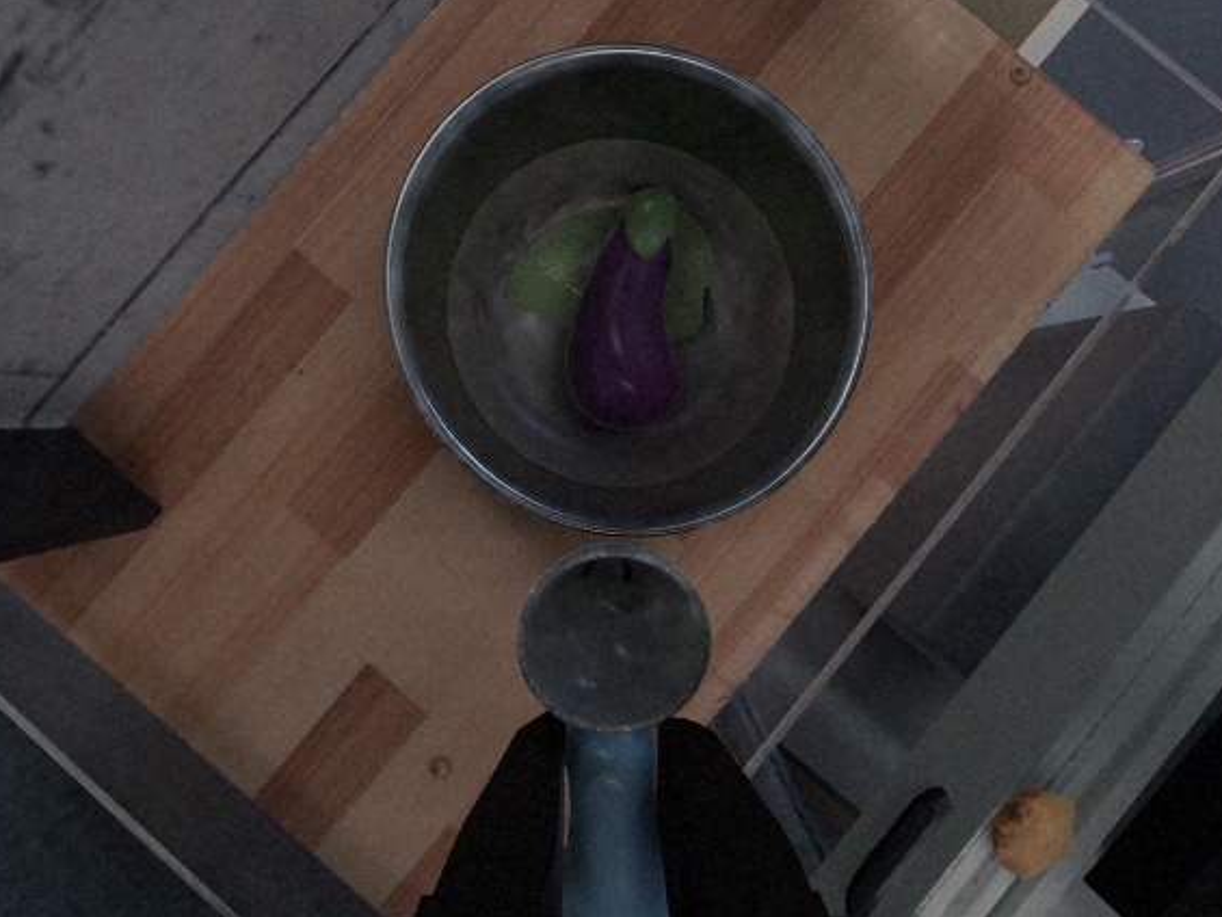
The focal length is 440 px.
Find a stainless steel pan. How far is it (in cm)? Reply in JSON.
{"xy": [699, 135], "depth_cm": 12.6}
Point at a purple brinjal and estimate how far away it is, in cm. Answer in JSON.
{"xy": [628, 319], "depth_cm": 13.3}
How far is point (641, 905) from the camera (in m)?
0.081
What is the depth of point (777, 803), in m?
0.276
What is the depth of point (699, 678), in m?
0.084
